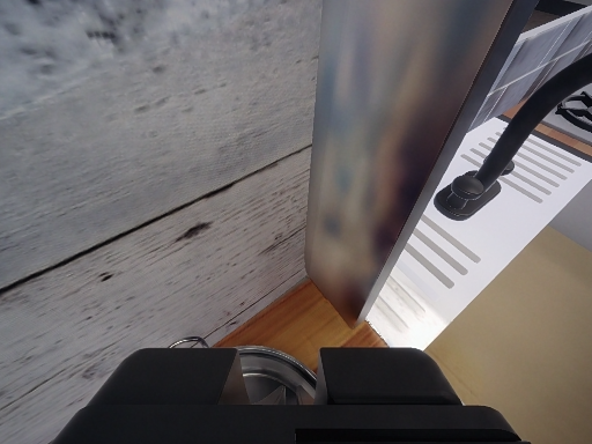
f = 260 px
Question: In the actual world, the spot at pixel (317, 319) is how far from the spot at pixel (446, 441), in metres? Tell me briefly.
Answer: From the spot at pixel (317, 319) to the spot at pixel (446, 441) it is 0.149 m.

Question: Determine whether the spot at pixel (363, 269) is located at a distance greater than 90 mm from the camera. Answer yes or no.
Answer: yes

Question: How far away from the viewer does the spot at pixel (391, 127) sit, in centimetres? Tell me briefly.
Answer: Looking through the camera, the spot at pixel (391, 127) is about 7.2 cm away.

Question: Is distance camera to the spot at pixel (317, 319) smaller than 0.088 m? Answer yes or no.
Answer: no

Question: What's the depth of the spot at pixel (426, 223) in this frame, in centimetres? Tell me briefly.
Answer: The camera is separated from the spot at pixel (426, 223) by 22.6 cm.

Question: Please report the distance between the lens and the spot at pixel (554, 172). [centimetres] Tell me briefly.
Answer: From where the picture was taken, the spot at pixel (554, 172) is about 26.7 cm away.

